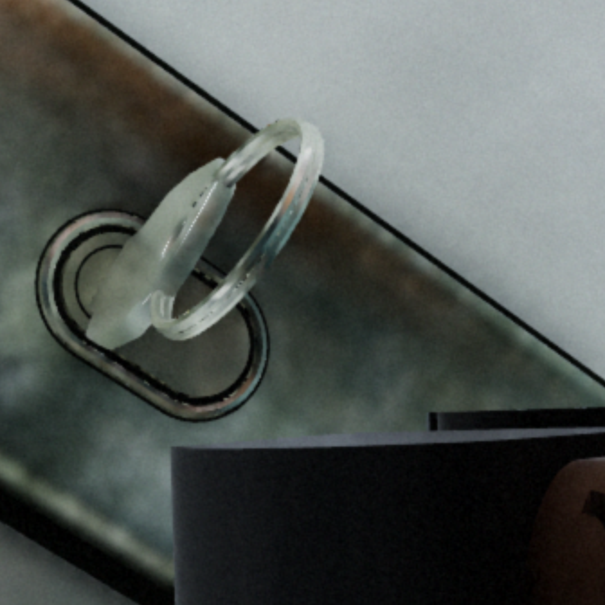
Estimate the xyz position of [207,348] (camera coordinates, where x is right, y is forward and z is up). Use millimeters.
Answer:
(-14, 220, -7)

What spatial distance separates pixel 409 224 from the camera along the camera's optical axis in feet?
0.82

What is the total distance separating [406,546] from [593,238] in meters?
0.23

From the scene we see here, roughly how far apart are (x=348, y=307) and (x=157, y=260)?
52mm

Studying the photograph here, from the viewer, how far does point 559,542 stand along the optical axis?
45mm

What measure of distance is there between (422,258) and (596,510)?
0.19 metres

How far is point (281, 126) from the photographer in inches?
6.95

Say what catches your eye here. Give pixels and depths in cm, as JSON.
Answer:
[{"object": "silver key", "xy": [197, 218], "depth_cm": 18.2}]

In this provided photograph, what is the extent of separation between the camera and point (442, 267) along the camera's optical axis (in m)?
0.25

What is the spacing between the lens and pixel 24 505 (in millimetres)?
216

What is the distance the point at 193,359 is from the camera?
0.718 feet

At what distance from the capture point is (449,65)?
0.26 m

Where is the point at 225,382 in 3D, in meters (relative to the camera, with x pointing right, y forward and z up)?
(-0.011, 0.220, -0.012)

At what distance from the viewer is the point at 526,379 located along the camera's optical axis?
24.3 centimetres
